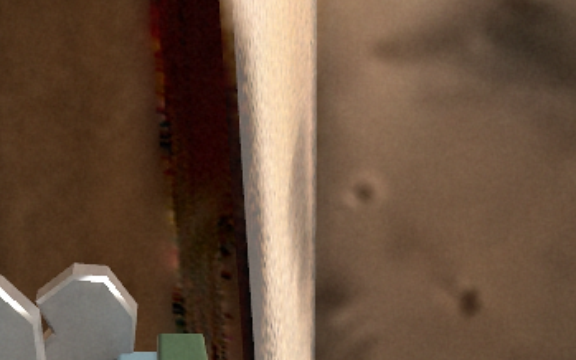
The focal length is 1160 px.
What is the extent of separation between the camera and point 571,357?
16.7 centimetres

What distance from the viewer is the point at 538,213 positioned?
16.0cm

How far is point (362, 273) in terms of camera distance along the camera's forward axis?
0.166m

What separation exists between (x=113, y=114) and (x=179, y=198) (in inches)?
0.60

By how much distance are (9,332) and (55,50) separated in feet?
0.267

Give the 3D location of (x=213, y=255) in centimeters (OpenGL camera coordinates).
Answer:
(-1.1, -1.1, -16.7)

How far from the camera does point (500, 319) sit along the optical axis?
166 mm

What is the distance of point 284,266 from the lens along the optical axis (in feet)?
0.420

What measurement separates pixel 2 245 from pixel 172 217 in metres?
0.027

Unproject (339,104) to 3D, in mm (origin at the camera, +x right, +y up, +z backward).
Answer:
(7, 10, -158)

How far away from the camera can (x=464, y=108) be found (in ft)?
0.513

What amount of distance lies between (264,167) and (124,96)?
0.050 metres

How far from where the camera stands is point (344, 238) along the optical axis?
165 millimetres

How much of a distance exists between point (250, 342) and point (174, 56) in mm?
58

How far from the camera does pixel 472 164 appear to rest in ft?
0.521

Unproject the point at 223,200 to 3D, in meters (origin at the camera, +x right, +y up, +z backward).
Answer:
(-0.009, -0.003, -0.163)

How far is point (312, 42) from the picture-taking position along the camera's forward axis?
150 mm
